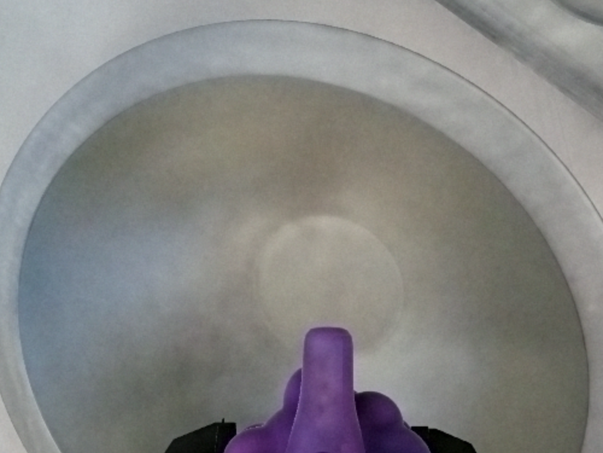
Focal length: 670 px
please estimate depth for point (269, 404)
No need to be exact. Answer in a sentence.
The distance between the lens and point (269, 404) is 22 cm.

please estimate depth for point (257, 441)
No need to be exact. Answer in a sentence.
The distance between the lens and point (257, 441) is 12 cm.

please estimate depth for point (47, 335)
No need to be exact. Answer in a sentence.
The distance between the lens and point (47, 335) is 19 cm.

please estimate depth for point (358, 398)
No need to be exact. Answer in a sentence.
The distance between the lens and point (358, 398) is 12 cm.

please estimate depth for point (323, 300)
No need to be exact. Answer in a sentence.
The distance between the lens and point (323, 300) is 22 cm.

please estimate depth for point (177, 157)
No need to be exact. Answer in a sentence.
The distance between the lens and point (177, 157) is 19 cm.

